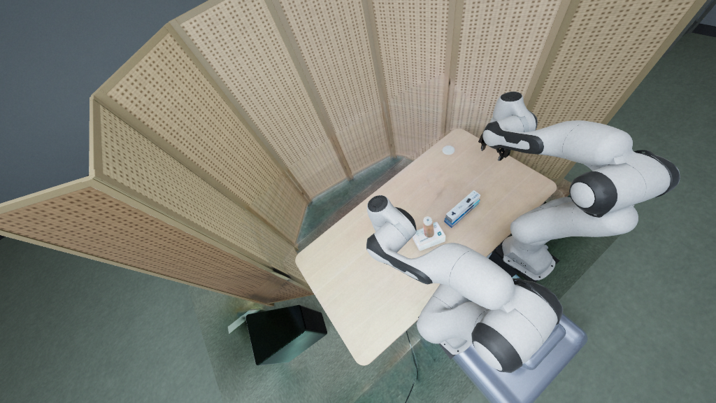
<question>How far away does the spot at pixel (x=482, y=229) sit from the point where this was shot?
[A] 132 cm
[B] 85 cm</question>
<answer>[A] 132 cm</answer>
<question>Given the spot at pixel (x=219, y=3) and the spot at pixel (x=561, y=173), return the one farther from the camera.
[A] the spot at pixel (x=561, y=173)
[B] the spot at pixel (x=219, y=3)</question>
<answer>[A] the spot at pixel (x=561, y=173)</answer>
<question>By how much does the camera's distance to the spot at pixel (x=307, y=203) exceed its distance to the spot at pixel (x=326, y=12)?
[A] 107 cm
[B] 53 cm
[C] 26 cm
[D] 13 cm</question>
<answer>[A] 107 cm</answer>
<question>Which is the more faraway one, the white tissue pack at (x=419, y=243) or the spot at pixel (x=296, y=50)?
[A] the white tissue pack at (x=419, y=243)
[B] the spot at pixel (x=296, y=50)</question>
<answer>[B] the spot at pixel (x=296, y=50)</answer>
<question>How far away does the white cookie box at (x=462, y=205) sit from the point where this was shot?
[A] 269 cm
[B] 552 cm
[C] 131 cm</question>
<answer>[C] 131 cm</answer>
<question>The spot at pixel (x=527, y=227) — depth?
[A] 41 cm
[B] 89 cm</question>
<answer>[B] 89 cm</answer>
